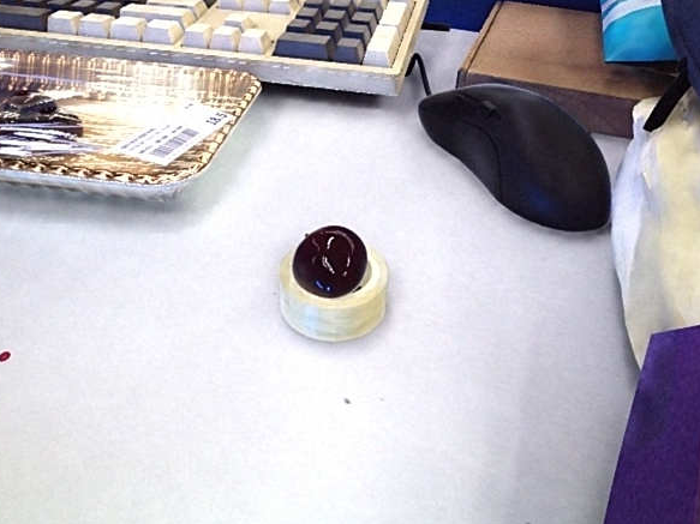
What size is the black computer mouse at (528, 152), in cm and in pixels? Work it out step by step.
Actual size: about 10.4 cm
Edges: (457, 87), (606, 224)
Size in the image = sqrt((606 - 457)^2 + (224 - 87)^2) = 202 px
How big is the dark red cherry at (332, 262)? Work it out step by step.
Actual size: about 2.8 cm
Edges: (291, 262), (368, 262)
Size in the image = 368 - 291 = 77 px
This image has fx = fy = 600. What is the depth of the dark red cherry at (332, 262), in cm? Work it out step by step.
Distance = focal length * actual size / size in the image = 600 * 2.8 / 77 = 21.8 cm
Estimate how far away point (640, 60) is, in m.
0.35
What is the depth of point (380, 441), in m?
0.18
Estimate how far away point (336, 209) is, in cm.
28.9
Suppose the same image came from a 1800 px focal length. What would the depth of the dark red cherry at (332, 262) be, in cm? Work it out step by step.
Distance = focal length * actual size / size in the image = 1800 * 2.8 / 77 = 65.5 cm
